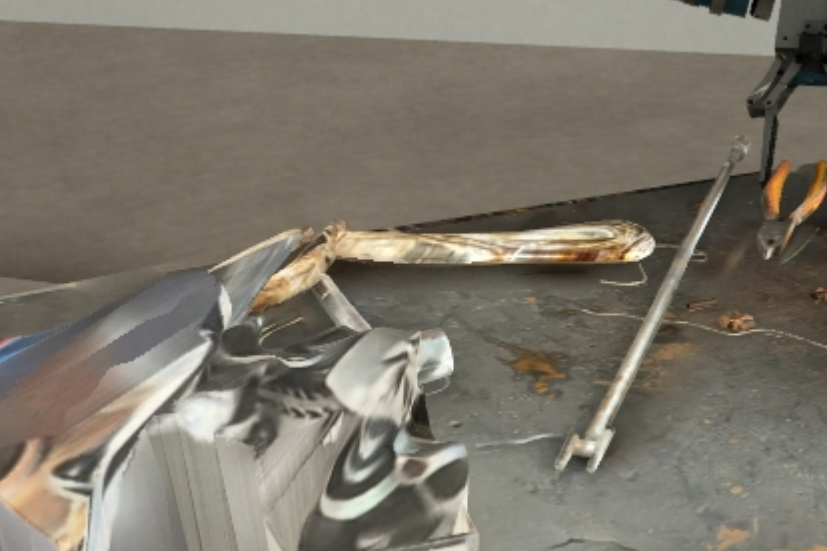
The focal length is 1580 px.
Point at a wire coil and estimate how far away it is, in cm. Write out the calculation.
Location: (364, 246)
Edges: (335, 248), (652, 241)
Size in the image = sqrt((652 - 335)**2 + (248 - 241)**2) = 317 px
True size ~ 30.6 cm
Distance from the camera = focal length * true size / size in the image = 1580 * 30.6 / 317 = 152.5 cm
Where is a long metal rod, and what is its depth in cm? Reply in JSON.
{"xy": [626, 374], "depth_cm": 131.5}
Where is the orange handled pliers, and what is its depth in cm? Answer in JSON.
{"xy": [770, 228], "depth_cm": 148.6}
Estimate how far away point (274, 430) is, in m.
1.063
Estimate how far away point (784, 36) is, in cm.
161.1
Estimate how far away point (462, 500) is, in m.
1.073
